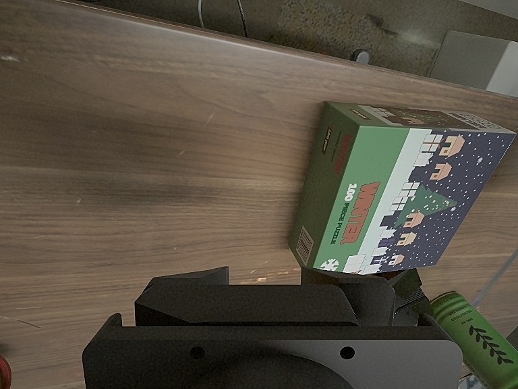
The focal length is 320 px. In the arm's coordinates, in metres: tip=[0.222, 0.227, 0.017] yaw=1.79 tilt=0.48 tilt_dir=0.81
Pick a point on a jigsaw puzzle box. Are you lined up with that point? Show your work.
Jigsaw puzzle box: at (409, 173)
Where the gripper would land: (227, 182)
Error right in the image ~ 0.141 m
Error up in the image ~ 0.015 m
Image right, in the arm's axes = (cos(yaw), sin(yaw)) = (cos(1.79), sin(1.79)) = (-0.217, 0.976)
Image up, in the arm's axes = (-sin(yaw), cos(yaw)) = (-0.976, -0.217)
Move = error right * image right + error up * image up = 0.141 * (-0.217, 0.976) + 0.015 * (-0.976, -0.217) = (-0.045, 0.134) m
Target = tip + move = (0.222, 0.227) + (-0.045, 0.134) = (0.177, 0.361) m
Length of the move = sqrt((-0.045)**2 + 0.134**2) = 0.141 m
Lined up (within 0.02 m)? 0.141 >= 0.02, so no
